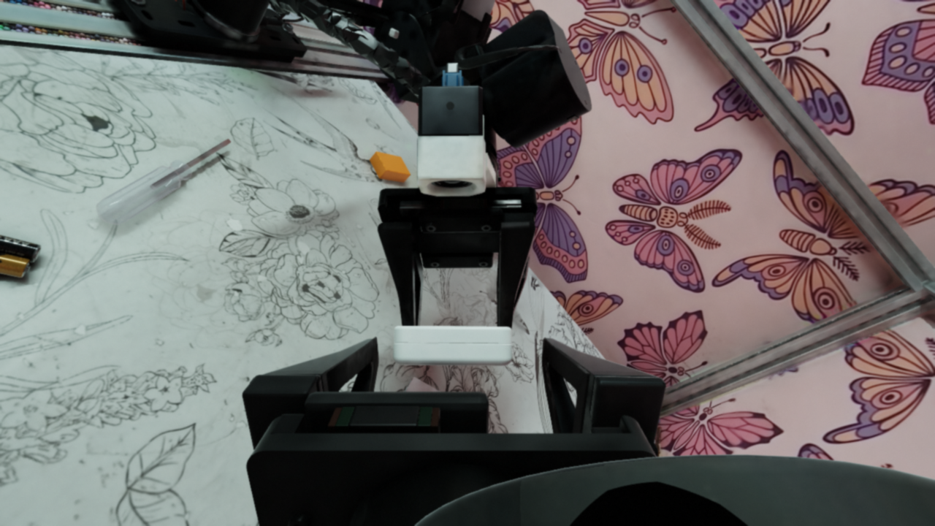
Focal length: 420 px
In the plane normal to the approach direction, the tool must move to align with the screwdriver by 21.4 cm left and 6.2 cm up.
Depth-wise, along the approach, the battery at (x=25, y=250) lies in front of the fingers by 3.7 cm.
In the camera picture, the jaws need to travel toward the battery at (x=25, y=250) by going up.
